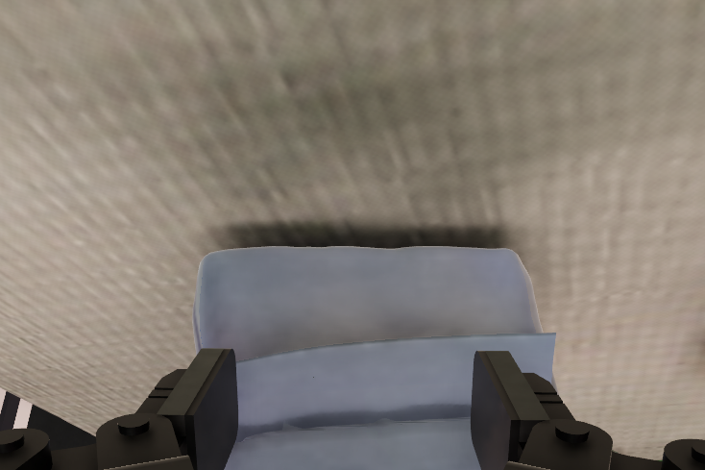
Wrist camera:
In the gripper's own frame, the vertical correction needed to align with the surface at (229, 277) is 0.011 m up.
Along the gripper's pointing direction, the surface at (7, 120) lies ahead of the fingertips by 0.050 m.
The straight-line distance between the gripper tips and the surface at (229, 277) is 0.074 m.
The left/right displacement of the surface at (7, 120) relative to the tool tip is 0.096 m left.
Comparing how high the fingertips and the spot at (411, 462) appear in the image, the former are higher.
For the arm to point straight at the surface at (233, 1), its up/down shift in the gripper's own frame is 0.083 m up.
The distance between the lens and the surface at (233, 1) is 0.154 m.
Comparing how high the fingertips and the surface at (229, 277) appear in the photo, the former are lower.
